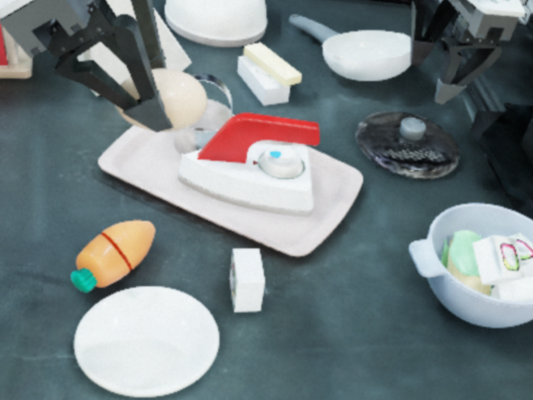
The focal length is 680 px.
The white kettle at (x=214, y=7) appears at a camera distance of 78.0 cm.
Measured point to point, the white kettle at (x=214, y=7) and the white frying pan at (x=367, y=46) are 19.3 cm apart.
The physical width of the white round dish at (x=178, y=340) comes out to 9.9 cm.
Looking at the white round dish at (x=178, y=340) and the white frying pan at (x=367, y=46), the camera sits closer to the white round dish.
